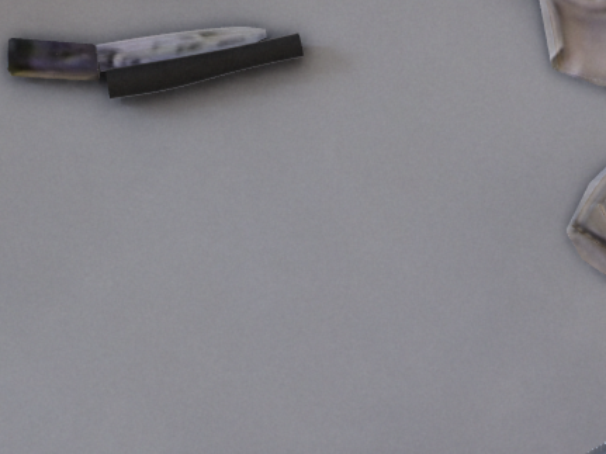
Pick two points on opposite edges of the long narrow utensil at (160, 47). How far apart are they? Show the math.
Physical size ~ 11.9 cm
Opposite edges: (98, 58), (258, 31)
Apparent size = sqrt((258 - 98)**2 + (58 - 31)**2) = 162 px
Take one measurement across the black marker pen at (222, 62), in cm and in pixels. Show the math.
Physical size ~ 12.3 cm
Opposite edges: (136, 80), (302, 47)
Apparent size = sqrt((302 - 136)**2 + (80 - 47)**2) = 169 px
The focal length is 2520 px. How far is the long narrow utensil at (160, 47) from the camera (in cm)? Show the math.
Distance = focal length * physical size / apparent size = 2520 * 11.9 / 162 = 185.1 cm
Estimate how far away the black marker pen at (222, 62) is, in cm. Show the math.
Distance = focal length * physical size / apparent size = 2520 * 12.3 / 169 = 183.4 cm
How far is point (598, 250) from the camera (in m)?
1.783
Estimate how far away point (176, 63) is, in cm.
183.2
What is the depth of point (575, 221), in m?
1.789
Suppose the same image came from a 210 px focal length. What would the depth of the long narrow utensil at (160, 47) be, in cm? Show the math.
Distance = focal length * physical size / apparent size = 210 * 11.9 / 162 = 15.4 cm
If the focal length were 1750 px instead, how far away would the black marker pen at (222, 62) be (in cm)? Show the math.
Distance = focal length * physical size / apparent size = 1750 * 12.3 / 169 = 127.4 cm
